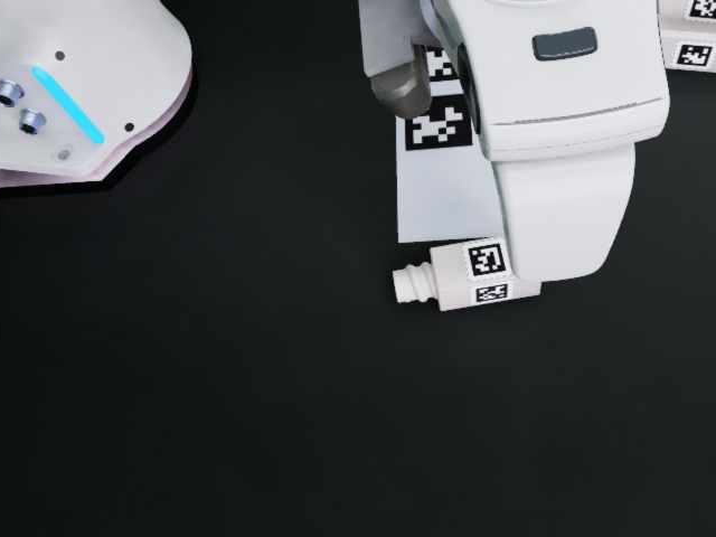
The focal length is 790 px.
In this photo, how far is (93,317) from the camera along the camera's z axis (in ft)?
1.748

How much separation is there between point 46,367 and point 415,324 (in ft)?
0.806

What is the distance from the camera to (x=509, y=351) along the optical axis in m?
0.480

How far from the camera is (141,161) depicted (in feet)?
1.933

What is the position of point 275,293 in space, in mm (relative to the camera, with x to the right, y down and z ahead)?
(-54, 17, 521)

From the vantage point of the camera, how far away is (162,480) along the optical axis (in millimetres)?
473

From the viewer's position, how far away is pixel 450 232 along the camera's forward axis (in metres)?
0.524

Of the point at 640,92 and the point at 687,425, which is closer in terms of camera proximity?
the point at 640,92

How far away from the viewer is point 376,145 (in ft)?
1.854

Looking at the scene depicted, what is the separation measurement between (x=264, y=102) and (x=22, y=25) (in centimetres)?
18.2

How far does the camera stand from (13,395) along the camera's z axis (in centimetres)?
51.4

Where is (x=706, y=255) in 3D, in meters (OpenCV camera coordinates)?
(0.214, -0.008, 0.491)

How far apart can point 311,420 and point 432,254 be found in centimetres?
12.4

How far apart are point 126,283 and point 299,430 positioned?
0.165 metres

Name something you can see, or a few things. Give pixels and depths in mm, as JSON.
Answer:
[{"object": "white threaded block", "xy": [473, 267], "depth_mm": 475}]

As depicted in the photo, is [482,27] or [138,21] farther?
[138,21]

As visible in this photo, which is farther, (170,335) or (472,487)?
(170,335)

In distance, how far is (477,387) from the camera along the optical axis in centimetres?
47.3
